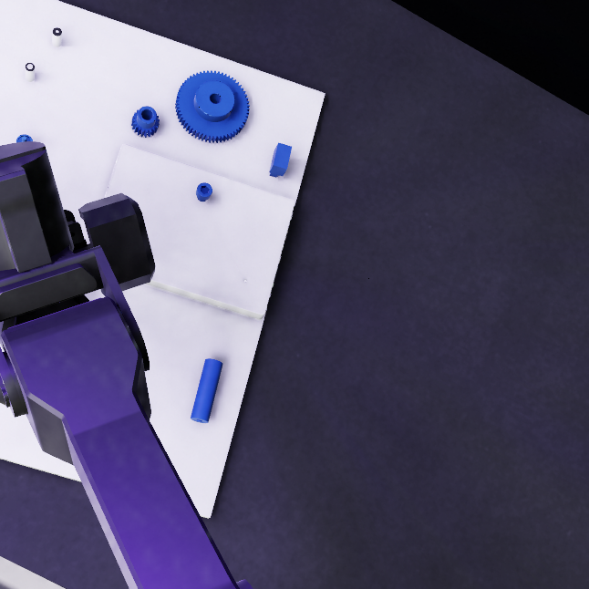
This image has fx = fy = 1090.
1. Let me know the depth of the large blue disc located at (218, 104).
Depth: 91.5 cm.
2. Need depth of pixel (550, 346) from the camera.
I'd say 95.4 cm.
3. How much is the distance from the large blue disc located at (218, 104) to pixel (550, 346)?
That's roughly 35.3 cm.
4. Say the depth of pixel (164, 584).
45.4 cm.
5. camera to pixel (141, 454) distance pls
50.8 cm, roughly.
6. Please verify whether the lens is less than 100 cm from the thin blue cylinder located at (212, 379). (Y/N)
Y
